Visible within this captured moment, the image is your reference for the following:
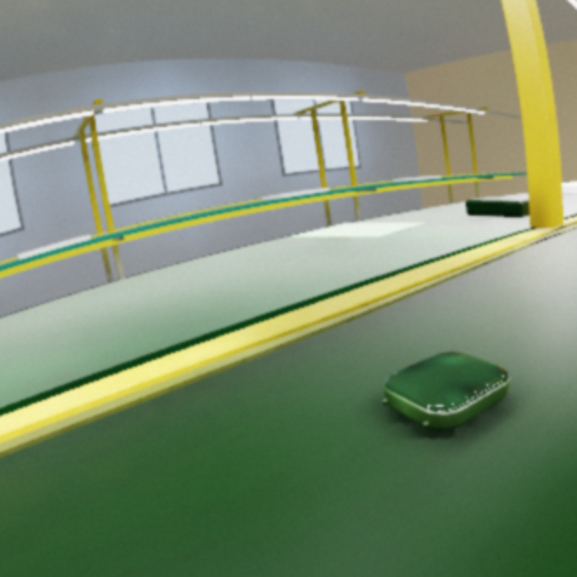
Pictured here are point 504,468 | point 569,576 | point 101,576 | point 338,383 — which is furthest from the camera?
point 338,383

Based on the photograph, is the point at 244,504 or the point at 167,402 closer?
the point at 244,504

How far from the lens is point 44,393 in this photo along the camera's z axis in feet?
0.775

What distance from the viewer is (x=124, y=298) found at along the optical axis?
1.561 ft

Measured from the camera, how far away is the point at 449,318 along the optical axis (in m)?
0.270

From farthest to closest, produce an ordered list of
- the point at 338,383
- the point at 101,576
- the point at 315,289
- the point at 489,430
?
the point at 315,289, the point at 338,383, the point at 489,430, the point at 101,576

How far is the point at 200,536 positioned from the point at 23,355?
0.936 feet

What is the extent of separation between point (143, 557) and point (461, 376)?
0.135 metres

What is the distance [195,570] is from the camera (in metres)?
0.102

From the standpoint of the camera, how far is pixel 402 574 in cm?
9.2

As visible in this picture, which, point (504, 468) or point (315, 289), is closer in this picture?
point (504, 468)

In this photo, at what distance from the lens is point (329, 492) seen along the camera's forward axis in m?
0.130

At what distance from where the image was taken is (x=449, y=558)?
0.094 metres

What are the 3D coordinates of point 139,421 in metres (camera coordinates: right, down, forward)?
(-0.072, 0.063, 0.194)

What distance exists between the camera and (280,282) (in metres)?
0.423

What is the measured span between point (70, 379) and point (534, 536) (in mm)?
261

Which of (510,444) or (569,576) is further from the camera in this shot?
(510,444)

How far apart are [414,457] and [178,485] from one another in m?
0.086

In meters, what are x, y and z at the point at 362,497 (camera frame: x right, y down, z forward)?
(0.024, 0.066, 0.125)

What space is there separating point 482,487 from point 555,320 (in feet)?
0.551

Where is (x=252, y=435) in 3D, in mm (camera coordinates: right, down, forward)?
(-15, 60, 171)

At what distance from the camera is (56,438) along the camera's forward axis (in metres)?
0.185
